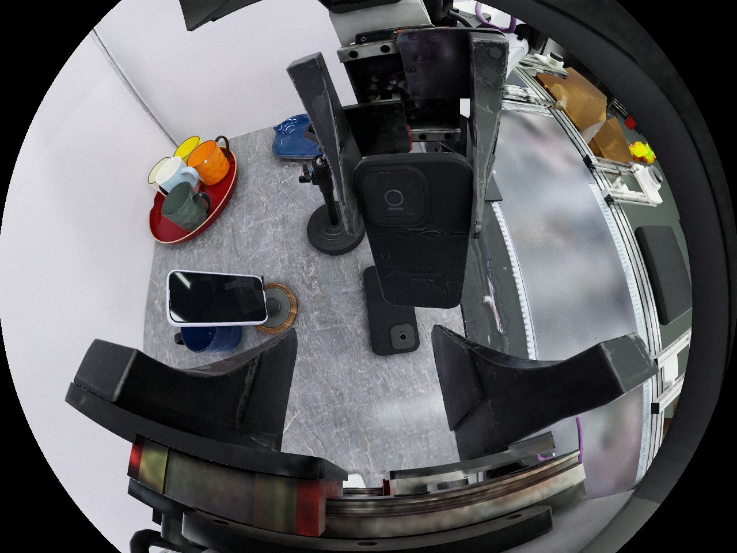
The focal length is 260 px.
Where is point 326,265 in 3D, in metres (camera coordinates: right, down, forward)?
(-0.075, -0.019, 0.455)

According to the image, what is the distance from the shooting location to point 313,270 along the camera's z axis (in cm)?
45.4

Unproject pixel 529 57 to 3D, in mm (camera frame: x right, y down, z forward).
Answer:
(751, -1020, 707)

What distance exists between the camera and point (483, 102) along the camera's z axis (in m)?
0.108

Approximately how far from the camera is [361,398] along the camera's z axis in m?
0.380

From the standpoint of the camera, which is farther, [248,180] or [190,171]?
[248,180]

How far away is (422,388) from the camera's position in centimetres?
37.8

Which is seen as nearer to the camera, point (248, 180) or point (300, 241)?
point (300, 241)

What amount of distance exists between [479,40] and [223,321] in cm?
37.6

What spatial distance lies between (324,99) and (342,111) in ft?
0.080

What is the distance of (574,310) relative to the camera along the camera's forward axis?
389mm

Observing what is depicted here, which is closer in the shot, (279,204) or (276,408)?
(276,408)

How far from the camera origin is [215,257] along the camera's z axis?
47.9 centimetres

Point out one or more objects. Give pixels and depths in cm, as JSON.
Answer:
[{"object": "orange mug", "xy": [206, 152], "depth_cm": 51.4}, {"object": "dark green mug", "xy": [187, 213], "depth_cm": 44.1}, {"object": "black phone", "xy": [428, 266], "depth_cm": 19.8}]

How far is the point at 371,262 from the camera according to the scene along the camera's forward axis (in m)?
0.451

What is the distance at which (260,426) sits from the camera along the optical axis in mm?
84

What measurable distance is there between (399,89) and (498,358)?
174mm

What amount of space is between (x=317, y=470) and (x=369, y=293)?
0.396m
